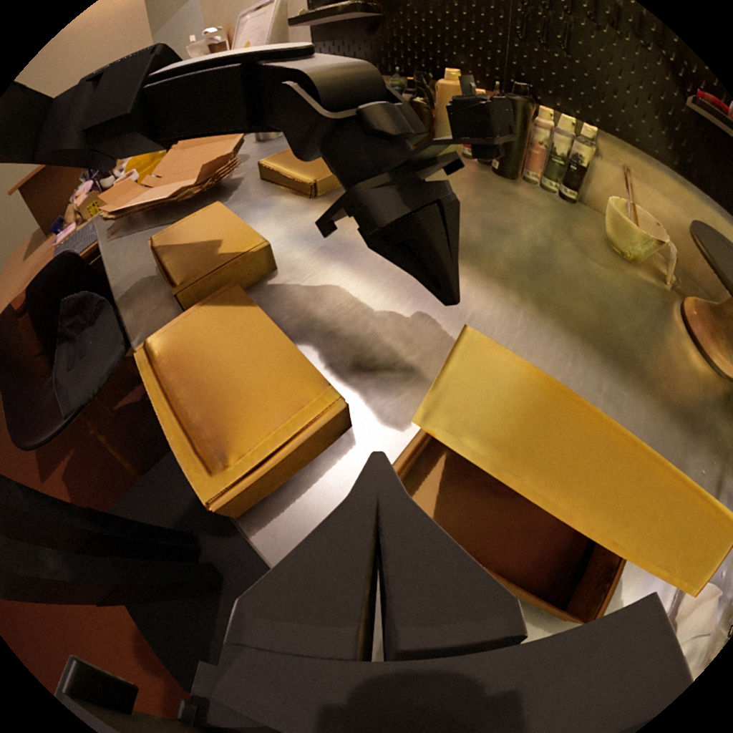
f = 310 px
<question>How far is the cream jug at pixel (633, 240) from me, looking through this camera? Give it in inches.</question>
<answer>It's about 13.1 in away.</answer>
<question>How far is the closed cardboard box at pixel (225, 373) from me, looking through this camera? Give it in inches.</question>
<answer>It's about 9.1 in away.</answer>
<question>How far is the black chair covering at pixel (87, 312) from me, looking through this camera? Give it in inches.</question>
<answer>It's about 26.2 in away.</answer>
<question>How far is the point at (349, 585) from me, looking through this camera? Give it in inches.</question>
<answer>It's about 1.6 in away.</answer>
